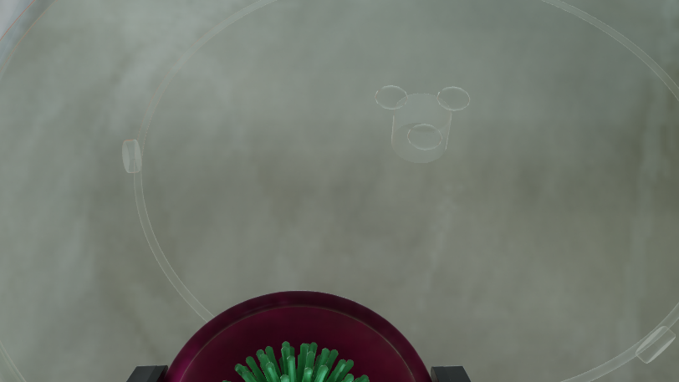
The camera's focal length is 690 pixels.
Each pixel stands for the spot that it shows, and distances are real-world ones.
**How much distance lies between point (387,367) and point (365,365), point to point?**
0.8 cm.

**Distance of point (395,347) from the lens?**
15.4 cm.

**Give the depth of point (365,365) relative to the camera.**
16.9 cm.

**how far away is point (196,335) from the camera in this shot**
15.3 cm.

**Looking at this photo, what's the depth of point (275,340)?**
17.0 cm.

**How far is it from point (395,347) over to point (196,335)?**
4.4 cm.

